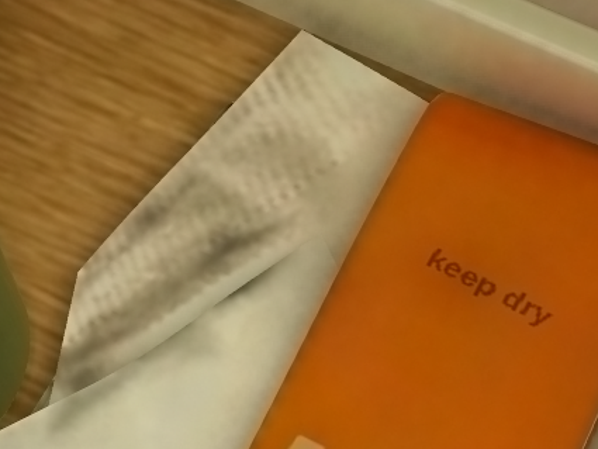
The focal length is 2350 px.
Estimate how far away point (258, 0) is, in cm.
82.9
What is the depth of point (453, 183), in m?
0.773
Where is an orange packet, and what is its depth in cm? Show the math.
Location: (500, 221)
Edge pixels: (326, 295), (597, 417)
Size in pixels = √((597 - 326)² + (417 - 295)²) = 297 px
Physical size ≈ 9.6 cm
Depth = focal length · physical size / size in pixels = 2350 · 9.6 / 297 = 76.0 cm
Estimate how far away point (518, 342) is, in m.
0.751
